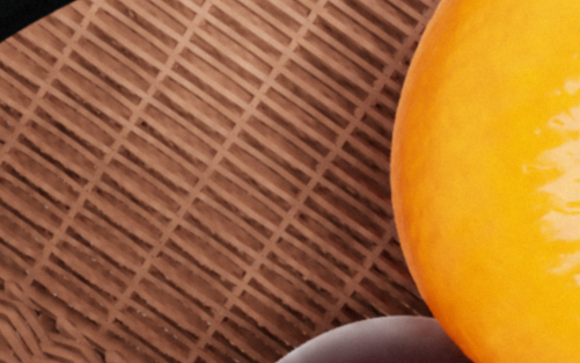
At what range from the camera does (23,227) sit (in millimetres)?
182

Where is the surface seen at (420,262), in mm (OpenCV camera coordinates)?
(16, 10, 110)

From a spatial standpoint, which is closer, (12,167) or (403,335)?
(403,335)

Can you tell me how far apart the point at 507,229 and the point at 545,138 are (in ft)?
0.04

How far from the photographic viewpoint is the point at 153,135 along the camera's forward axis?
0.18 metres

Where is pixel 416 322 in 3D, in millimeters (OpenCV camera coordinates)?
(19, 22, 138)

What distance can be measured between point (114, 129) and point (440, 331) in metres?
0.08

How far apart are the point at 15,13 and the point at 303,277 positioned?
0.16m

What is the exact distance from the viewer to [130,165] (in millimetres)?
177

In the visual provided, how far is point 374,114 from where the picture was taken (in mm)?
166

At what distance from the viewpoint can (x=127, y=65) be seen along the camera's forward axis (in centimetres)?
17.6

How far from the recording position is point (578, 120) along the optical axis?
3.87 inches

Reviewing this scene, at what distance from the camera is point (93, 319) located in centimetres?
17.9

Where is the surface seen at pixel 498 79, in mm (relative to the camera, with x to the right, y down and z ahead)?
(23, -11, 101)

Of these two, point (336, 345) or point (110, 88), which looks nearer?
point (336, 345)

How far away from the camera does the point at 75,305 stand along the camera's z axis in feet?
0.59

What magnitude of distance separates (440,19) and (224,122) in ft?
0.23

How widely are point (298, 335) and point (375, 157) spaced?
1.47 inches

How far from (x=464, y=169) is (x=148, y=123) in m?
0.09

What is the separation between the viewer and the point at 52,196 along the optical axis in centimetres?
17.9

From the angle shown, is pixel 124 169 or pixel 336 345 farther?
pixel 124 169
